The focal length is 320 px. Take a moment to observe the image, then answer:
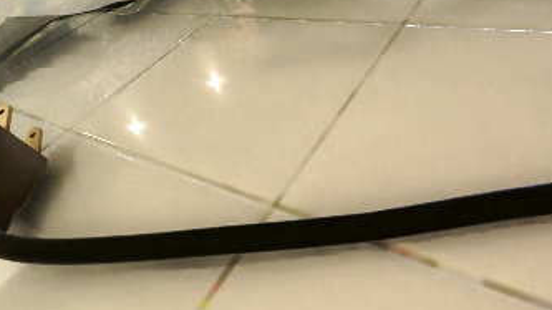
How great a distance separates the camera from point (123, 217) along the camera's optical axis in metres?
0.097

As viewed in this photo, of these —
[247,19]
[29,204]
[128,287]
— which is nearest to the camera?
[128,287]

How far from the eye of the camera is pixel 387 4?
0.172m

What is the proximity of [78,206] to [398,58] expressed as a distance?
5.11 inches

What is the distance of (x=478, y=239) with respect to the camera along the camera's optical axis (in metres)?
0.071

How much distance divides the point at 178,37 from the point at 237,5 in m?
0.043

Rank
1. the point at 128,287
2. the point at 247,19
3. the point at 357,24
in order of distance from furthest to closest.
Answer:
the point at 247,19
the point at 357,24
the point at 128,287

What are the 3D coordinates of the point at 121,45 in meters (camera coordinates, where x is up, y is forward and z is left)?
(0.063, 0.205, 0.094)

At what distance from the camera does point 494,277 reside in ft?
0.211

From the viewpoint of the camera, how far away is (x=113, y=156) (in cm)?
12.2

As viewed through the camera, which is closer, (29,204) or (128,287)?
(128,287)

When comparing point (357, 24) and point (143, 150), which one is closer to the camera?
point (143, 150)

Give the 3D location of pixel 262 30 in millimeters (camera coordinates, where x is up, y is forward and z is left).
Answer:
(61, 179, 8)

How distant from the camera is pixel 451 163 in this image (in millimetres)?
89

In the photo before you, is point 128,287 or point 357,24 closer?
point 128,287

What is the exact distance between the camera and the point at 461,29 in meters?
0.141

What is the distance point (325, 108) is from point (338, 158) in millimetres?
26

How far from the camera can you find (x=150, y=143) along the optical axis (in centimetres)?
12.4

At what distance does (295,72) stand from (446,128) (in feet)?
0.215

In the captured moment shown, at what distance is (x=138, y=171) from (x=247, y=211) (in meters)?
0.048

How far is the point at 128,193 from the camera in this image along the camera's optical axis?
0.346 ft

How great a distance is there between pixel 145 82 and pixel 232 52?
0.046 m

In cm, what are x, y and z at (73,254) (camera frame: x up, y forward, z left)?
(-2.5, 7.5, 5.1)
